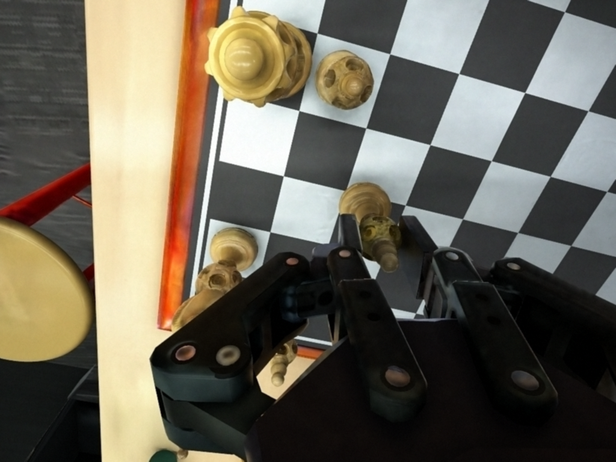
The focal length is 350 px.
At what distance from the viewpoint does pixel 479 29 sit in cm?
18.2

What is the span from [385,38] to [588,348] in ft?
0.533

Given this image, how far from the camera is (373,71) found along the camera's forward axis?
19.1cm

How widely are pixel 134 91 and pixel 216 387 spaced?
0.662ft

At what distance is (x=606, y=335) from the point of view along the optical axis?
0.301 ft

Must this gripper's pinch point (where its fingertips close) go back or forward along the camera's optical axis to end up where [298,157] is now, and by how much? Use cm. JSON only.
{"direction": "forward", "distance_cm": 4.4}

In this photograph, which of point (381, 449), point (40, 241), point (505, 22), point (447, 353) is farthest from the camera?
point (40, 241)

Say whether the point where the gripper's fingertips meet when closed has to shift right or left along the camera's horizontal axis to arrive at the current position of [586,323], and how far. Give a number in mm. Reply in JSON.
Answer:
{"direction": "right", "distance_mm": 43}

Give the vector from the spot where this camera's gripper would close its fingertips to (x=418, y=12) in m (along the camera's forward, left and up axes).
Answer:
(0.011, -0.024, 0.111)

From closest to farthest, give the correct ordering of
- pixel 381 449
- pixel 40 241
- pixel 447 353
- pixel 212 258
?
pixel 381 449
pixel 447 353
pixel 212 258
pixel 40 241

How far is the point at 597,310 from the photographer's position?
0.313ft

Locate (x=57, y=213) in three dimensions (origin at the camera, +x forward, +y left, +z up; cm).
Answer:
(132.8, 94.5, 6.7)

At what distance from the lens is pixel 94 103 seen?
218mm

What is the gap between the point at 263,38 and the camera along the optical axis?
9.6 centimetres

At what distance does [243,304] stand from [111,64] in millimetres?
191

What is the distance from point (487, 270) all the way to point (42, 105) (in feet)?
4.795

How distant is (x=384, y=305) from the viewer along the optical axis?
3.52 inches

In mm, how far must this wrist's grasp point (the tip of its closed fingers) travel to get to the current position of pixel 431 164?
74

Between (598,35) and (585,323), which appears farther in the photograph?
(598,35)

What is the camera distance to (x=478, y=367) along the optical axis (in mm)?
77

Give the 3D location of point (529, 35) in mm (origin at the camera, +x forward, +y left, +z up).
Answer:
(183, -115, 102)

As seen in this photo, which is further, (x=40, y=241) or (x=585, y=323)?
(x=40, y=241)

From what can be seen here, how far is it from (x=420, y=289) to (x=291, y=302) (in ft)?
0.171

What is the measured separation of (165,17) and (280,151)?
0.097m

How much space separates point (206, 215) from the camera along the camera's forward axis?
22.8 cm

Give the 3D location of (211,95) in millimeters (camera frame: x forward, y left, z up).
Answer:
(196, 54, 75)

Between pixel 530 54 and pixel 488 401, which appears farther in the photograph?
pixel 530 54
